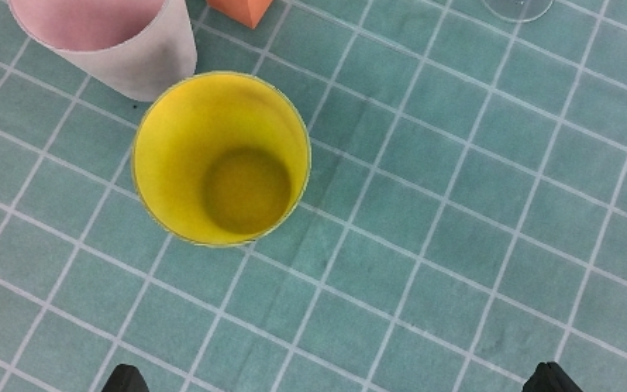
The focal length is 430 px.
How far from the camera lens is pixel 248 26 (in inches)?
11.06

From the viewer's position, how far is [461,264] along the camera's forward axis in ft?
0.853

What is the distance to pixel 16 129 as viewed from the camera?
0.879ft

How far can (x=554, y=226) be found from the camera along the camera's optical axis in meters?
0.265

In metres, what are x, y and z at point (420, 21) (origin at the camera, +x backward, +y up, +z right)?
(-0.285, 0.114, 0.070)

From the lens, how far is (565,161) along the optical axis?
272 mm

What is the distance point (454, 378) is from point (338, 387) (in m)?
0.067

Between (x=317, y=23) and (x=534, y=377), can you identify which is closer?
(x=534, y=377)

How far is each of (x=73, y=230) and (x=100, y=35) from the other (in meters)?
0.119

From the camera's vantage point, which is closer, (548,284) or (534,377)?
(534,377)

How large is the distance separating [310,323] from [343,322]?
19mm

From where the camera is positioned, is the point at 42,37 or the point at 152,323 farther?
the point at 152,323

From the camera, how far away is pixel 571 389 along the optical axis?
104mm

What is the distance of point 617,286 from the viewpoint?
0.259 metres

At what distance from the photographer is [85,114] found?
0.888ft

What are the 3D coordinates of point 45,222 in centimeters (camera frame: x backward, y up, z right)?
(-25.9, -1.6, -16.2)

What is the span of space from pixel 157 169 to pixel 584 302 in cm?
25.2

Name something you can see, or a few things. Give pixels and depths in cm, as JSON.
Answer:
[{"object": "yellow cup", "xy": [219, 178], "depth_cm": 26.2}]
